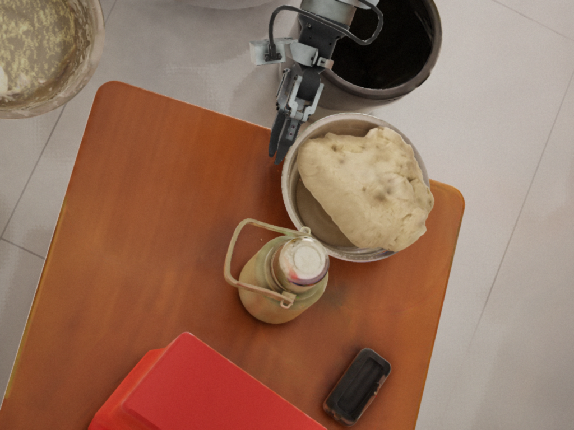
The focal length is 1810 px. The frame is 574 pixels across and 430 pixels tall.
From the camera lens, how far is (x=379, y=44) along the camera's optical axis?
10.169 feet

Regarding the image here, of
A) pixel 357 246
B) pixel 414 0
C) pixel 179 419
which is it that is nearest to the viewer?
pixel 179 419

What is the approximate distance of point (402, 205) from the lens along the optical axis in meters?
2.501

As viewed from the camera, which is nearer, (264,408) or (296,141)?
(264,408)

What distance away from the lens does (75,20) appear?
251.0 centimetres

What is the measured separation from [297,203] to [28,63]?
433 mm

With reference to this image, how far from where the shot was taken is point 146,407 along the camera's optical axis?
7.309ft

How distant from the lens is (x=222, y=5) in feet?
10.003

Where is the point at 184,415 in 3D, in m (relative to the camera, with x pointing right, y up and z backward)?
(-0.126, -0.248, -2.237)

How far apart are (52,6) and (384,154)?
0.510 m

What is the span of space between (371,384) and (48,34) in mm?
668

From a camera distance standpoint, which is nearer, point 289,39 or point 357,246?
point 289,39

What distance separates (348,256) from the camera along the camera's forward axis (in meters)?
2.540

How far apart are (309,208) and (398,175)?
157 millimetres

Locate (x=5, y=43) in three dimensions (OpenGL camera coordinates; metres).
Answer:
(-0.390, 0.237, -2.510)

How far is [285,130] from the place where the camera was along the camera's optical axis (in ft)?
7.787

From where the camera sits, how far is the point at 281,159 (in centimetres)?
239.1
